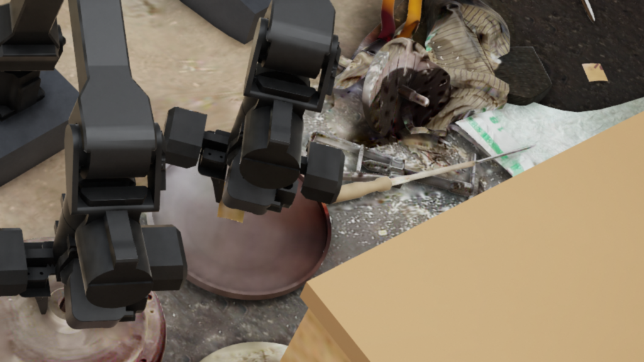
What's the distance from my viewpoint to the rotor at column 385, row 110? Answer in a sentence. The range from the camera to the rotor at column 385, row 110 is 6.7 ft.
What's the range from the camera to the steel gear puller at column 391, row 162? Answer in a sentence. The distance between the lens and the steel gear puller at column 391, row 162 is 6.6 ft.
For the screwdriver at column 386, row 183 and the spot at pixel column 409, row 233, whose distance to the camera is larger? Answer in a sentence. Of the screwdriver at column 386, row 183 and the spot at pixel column 409, row 233, the camera is farther from the screwdriver at column 386, row 183.
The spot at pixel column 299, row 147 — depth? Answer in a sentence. In camera coordinates, the spot at pixel column 299, row 147 has a depth of 5.4 ft.
